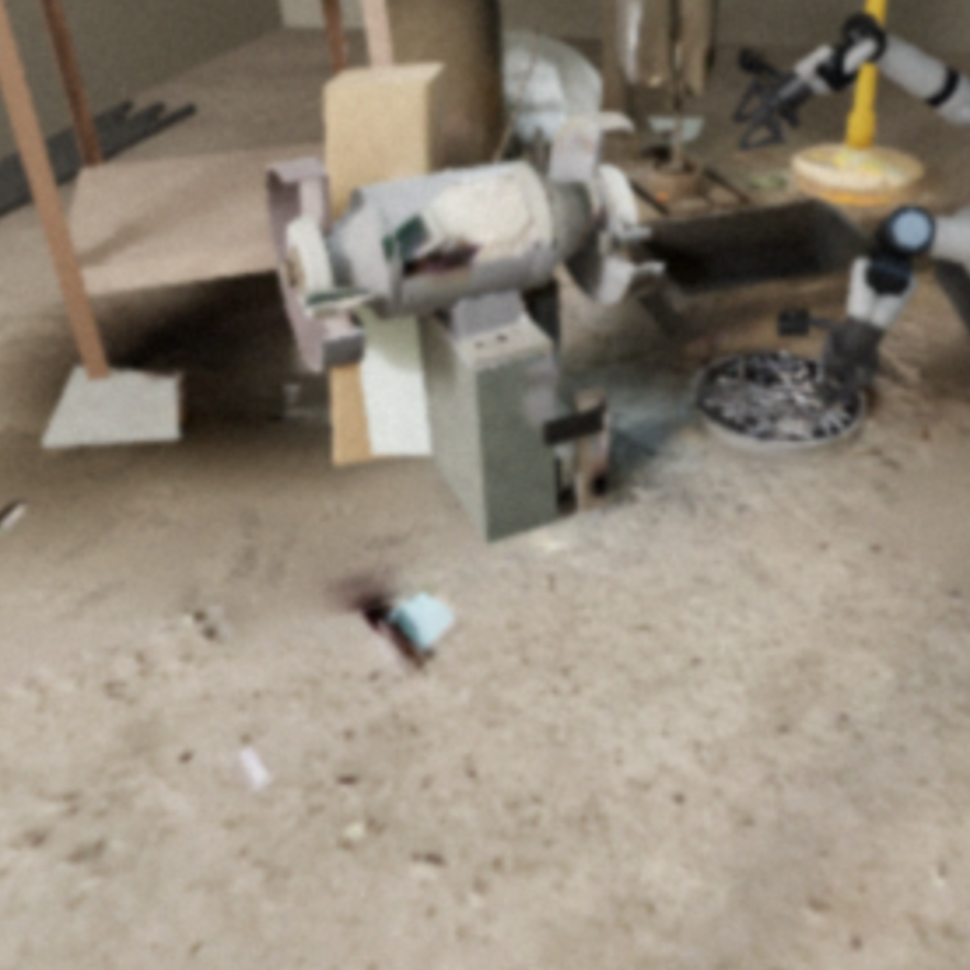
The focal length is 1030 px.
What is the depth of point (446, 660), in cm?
113.5
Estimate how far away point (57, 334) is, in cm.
181.3
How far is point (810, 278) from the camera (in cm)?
167.9
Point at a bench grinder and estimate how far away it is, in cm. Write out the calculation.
Pixel: (481, 218)
Opposite edges: (455, 171), (512, 535)
Size in the image = √((512 − 455)² + (535 − 171)²) = 368 px
True size ≈ 45.9 cm
Distance from the camera = focal length × true size / size in the image = 1030 × 45.9 / 368 = 128.5 cm
